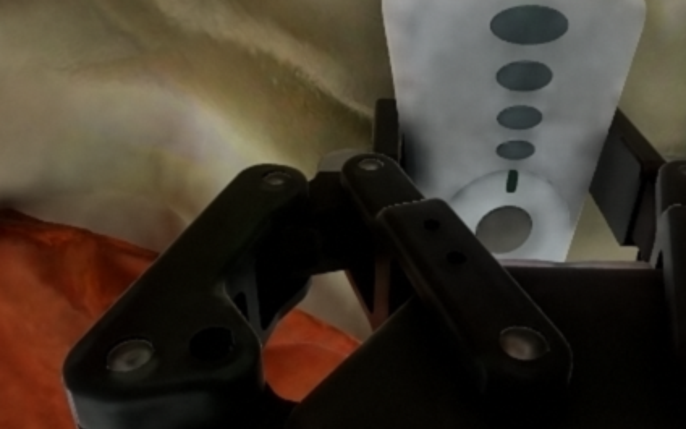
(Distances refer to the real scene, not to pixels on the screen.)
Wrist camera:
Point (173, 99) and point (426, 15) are 9.7 centimeters apart.
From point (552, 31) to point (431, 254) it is 7.0 centimeters.
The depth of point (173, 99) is 19.3 centimeters.
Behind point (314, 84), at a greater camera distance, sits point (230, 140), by 2.7 centimeters.
